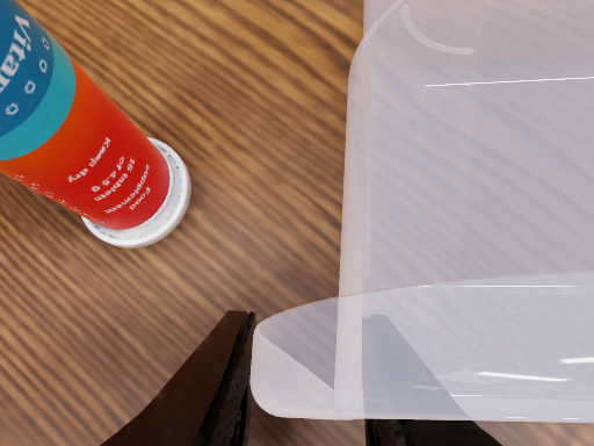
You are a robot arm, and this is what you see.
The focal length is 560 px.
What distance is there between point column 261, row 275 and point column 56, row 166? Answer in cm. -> 6.7 cm.
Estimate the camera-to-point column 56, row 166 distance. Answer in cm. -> 11.4 cm.
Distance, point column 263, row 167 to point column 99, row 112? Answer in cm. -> 6.2 cm.
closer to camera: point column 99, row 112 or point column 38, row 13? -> Point column 99, row 112.
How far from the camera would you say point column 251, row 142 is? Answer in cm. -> 17.3 cm.
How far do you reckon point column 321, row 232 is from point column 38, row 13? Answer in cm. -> 12.8 cm.
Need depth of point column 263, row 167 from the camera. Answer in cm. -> 17.1 cm.
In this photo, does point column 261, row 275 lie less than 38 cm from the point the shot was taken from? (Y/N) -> Y.
